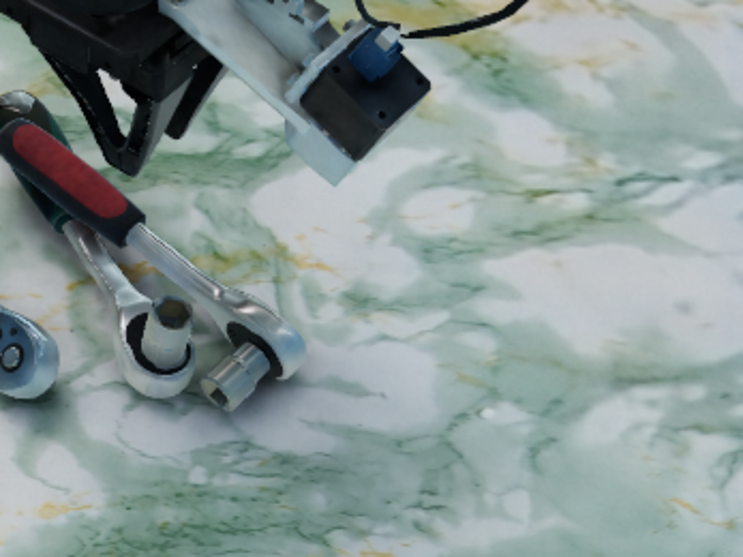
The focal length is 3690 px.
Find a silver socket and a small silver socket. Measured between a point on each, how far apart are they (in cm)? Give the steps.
Silver socket: pixel (170, 322), depth: about 138.8 cm
Small silver socket: pixel (219, 384), depth: about 138.6 cm
Difference in the image plane: about 3.0 cm
Depth difference = 138.8 - 138.6 = 0.2 cm
Distance = sqrt(difference in the image plane^2 + depth difference^2) = sqrt(3.0^2 + 0.2^2) = 3.0 cm
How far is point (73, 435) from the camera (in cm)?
138.5
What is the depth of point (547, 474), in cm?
139.6
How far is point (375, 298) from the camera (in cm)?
144.4
